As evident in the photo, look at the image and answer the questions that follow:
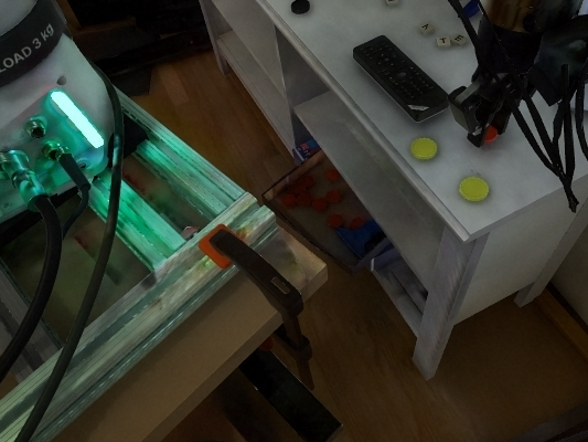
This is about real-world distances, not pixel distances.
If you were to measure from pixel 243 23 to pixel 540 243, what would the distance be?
0.923m

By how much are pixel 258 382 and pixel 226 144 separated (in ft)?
2.542

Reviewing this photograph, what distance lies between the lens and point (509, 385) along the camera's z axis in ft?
3.575

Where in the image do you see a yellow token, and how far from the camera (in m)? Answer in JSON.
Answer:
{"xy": [476, 187], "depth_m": 0.613}

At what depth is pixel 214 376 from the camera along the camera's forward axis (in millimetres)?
430

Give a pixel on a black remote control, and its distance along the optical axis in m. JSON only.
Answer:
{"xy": [415, 92], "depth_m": 0.681}

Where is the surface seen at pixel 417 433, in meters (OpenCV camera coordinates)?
(0.253, 0.435, 1.056)

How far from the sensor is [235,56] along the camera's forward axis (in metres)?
1.543

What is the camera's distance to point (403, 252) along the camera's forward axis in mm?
933

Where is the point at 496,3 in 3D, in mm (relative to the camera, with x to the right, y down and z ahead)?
(183, -196, 468)

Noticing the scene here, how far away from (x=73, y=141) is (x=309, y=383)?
356mm

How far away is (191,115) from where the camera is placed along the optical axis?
163.0 cm

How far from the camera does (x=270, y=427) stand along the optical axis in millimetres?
1092

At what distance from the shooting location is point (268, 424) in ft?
3.591

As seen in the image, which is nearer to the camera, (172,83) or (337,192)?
(337,192)

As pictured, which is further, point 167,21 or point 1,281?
point 167,21

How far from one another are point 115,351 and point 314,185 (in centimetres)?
81.6

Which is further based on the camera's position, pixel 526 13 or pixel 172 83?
pixel 172 83

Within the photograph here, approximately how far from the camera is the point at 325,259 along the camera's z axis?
129.7cm
